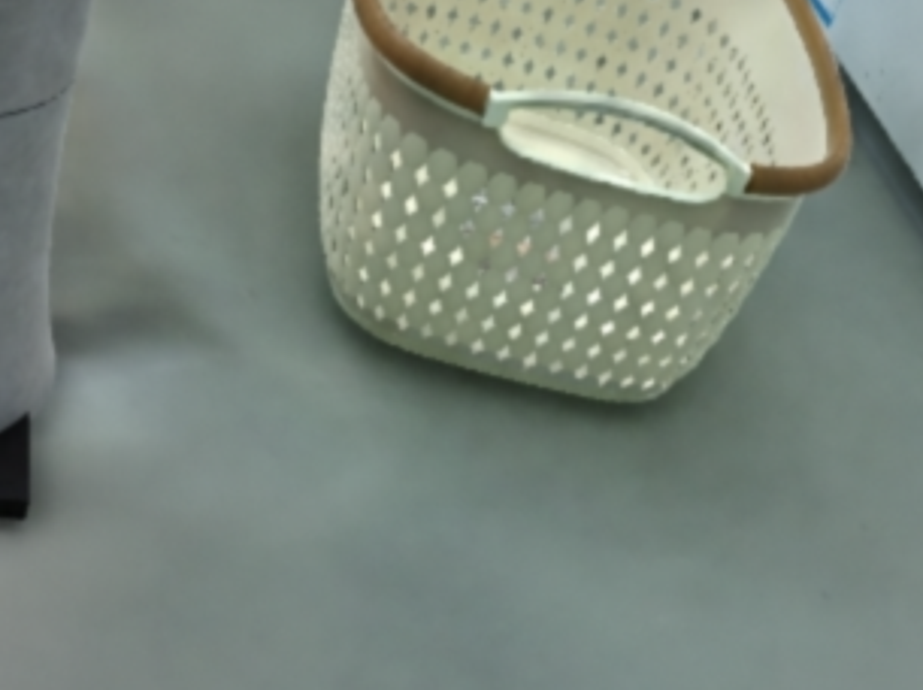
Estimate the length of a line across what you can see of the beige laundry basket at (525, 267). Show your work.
Real size ≈ 23.2 cm
Edge pixels: (329, 80), (850, 145)
Apparent size = sqrt((850 - 329)^2 + (145 - 80)^2) = 525 px
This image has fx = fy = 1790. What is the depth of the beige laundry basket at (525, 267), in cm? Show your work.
Distance from the camera = focal length * real size / apparent size = 1790 * 23.2 / 525 = 79.1 cm
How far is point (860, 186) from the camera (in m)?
1.128
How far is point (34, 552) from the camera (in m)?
0.640
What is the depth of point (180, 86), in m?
0.927
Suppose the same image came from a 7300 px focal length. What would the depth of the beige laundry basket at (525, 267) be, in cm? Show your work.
Distance from the camera = focal length * real size / apparent size = 7300 * 23.2 / 525 = 322.6 cm
